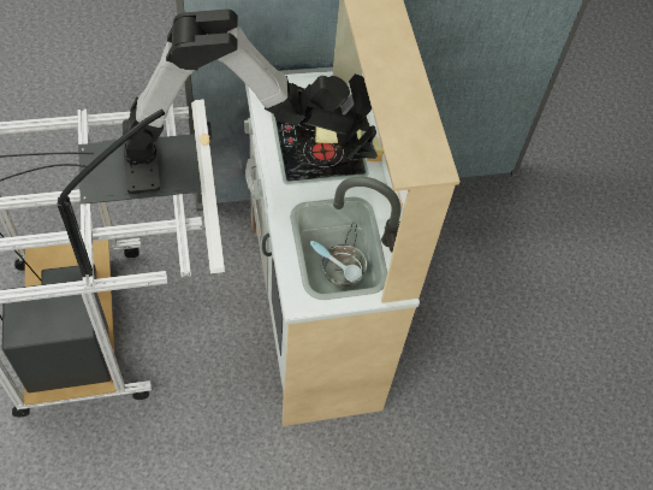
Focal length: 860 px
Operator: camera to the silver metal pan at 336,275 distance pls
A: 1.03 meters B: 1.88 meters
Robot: B: 1.88 meters
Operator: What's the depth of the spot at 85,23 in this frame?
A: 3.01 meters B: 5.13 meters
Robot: A: 3.01 meters
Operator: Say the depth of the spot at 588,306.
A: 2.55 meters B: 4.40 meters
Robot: A: 2.55 meters
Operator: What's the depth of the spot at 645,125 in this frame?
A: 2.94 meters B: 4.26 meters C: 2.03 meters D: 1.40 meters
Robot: A: 2.94 meters
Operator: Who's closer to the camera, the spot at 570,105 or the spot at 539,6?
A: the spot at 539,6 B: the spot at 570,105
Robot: A: the spot at 539,6
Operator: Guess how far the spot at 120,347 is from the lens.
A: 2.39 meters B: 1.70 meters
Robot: A: 2.39 meters
